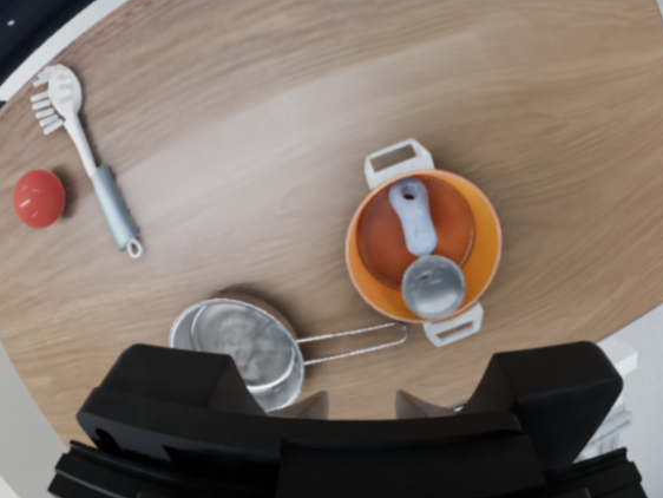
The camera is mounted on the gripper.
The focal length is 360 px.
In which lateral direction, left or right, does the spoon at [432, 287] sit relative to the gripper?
For the spoon at [432, 287], it's right.

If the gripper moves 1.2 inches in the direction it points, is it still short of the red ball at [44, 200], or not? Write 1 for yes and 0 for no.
1

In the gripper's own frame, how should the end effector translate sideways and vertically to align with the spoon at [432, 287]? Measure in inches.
Move the gripper 1.7 inches to the right and 0.5 inches up.

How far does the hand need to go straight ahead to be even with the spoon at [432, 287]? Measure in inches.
Around 2.8 inches to go.

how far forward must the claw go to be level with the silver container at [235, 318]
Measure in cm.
Approx. 8.6 centimetres.

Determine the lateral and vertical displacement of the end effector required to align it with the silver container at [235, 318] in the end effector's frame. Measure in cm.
To center the silver container at [235, 318] on the tool axis, the gripper moves 8.8 centimetres to the left and 2.5 centimetres down.

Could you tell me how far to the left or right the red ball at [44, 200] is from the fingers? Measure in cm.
From here, 22.7 centimetres to the left.

